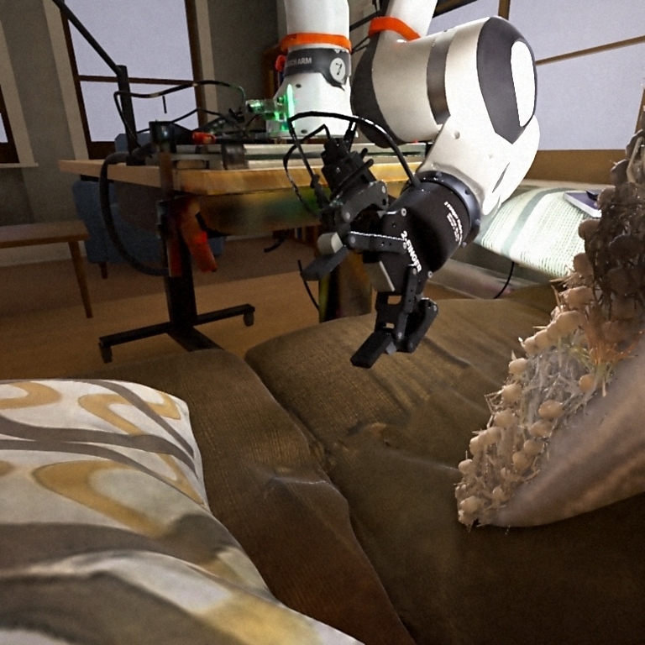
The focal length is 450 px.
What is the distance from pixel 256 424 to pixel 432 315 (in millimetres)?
221

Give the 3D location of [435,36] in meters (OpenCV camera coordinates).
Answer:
(0.106, -0.270, 0.422)

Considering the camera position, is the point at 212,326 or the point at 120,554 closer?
the point at 120,554

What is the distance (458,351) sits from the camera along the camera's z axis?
2.129ft

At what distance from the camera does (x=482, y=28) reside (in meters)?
0.39

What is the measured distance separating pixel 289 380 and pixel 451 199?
32.3 centimetres

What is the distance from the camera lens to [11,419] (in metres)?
0.25

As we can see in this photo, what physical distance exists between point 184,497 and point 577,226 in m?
0.89

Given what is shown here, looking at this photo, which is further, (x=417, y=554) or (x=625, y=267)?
(x=417, y=554)

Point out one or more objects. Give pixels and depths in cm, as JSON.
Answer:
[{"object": "white fringed pillow", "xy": [553, 422], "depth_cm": 29.0}]

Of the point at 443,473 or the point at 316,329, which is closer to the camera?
the point at 443,473

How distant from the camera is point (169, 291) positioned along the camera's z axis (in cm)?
175.3

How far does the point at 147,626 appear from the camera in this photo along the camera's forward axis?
3.50 inches

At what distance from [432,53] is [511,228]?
2.016ft

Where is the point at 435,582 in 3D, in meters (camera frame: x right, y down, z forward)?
(0.081, 0.187, 0.323)

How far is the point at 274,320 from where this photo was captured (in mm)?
2145

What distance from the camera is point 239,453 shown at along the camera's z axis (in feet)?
1.43

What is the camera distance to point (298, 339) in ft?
2.28
